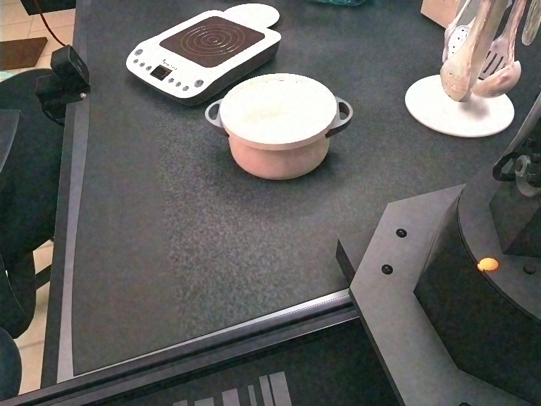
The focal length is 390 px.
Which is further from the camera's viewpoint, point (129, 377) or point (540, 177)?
point (129, 377)

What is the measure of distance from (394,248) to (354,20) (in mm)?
478

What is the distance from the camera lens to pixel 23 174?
2.442ft

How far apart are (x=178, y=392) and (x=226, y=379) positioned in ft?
0.113

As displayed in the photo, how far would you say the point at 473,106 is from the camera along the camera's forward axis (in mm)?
450

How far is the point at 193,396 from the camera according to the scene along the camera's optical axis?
10.72 inches

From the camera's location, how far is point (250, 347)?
10.73 inches

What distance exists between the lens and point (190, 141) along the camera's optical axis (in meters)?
0.450

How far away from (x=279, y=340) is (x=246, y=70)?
363 millimetres

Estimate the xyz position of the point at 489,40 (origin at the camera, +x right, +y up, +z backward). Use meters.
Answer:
(0.227, 0.168, -0.400)

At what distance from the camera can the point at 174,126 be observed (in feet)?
1.541

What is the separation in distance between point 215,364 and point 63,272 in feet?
0.563

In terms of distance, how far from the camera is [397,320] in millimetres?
250

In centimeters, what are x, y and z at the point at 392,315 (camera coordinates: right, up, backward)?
(7.9, -7.3, -25.2)

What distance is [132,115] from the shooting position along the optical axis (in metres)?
0.488

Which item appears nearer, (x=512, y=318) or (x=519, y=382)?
(x=512, y=318)

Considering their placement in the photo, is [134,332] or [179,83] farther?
[179,83]
